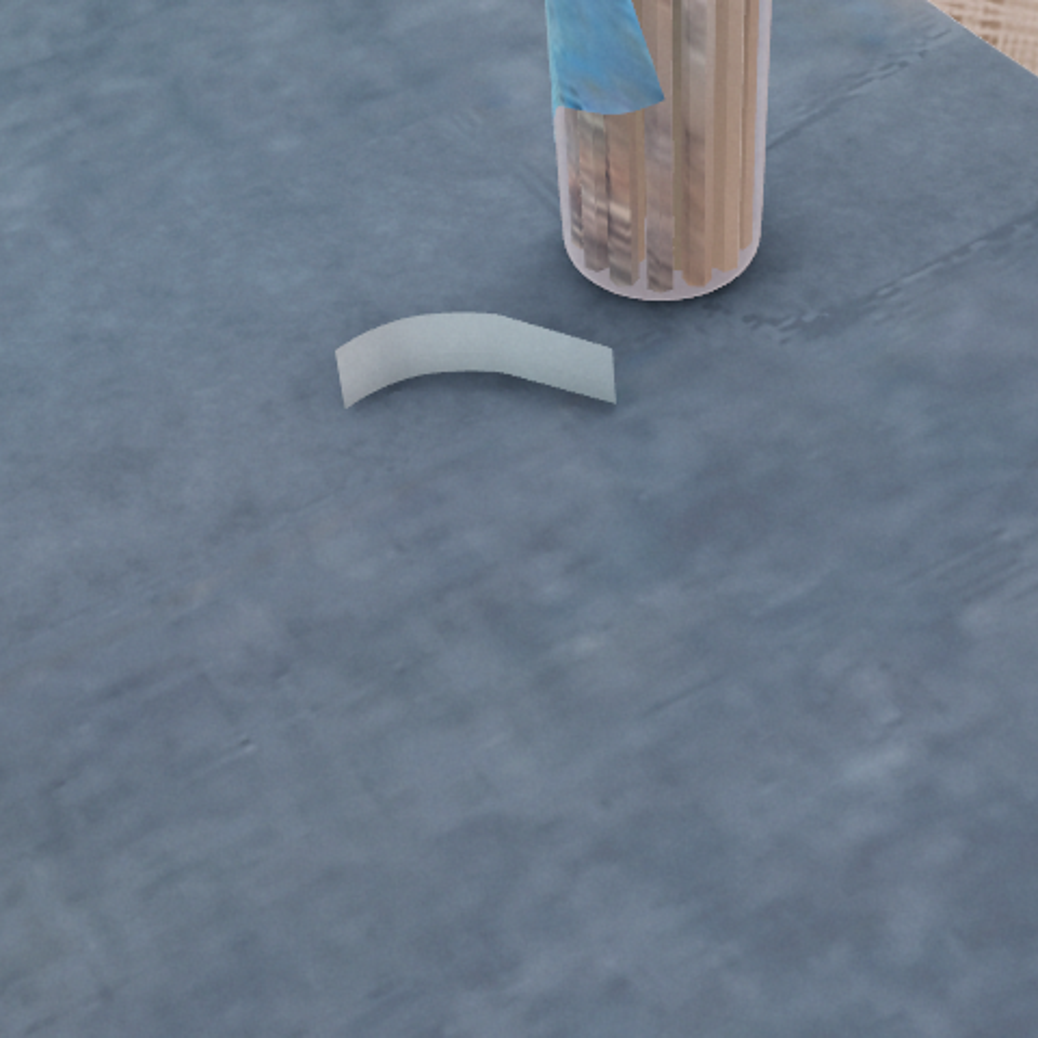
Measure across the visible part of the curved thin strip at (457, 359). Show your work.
Actual span ≈ 6.6 cm
Opposite edges: (337, 361), (611, 357)
Span in the image = sqrt((611 - 337)^2 + (361 - 357)^2) = 274 px
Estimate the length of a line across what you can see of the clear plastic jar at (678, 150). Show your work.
Actual span ≈ 5.2 cm
Opposite edges: (556, 150), (764, 150)
Span in the image = 764 - 556 = 208 px
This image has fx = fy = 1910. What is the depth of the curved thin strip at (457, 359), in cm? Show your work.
Depth = focal length * actual span / span in the image = 1910 * 6.6 / 274 = 46.0 cm
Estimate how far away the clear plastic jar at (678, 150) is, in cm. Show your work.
Depth = focal length * actual span / span in the image = 1910 * 5.2 / 208 = 47.8 cm
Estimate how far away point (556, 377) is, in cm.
47.2
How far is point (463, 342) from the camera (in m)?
0.474
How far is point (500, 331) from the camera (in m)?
0.470
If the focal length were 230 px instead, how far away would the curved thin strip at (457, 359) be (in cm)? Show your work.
Depth = focal length * actual span / span in the image = 230 * 6.6 / 274 = 5.5 cm
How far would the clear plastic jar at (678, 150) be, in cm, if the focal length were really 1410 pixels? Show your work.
Depth = focal length * actual span / span in the image = 1410 * 5.2 / 208 = 35.2 cm
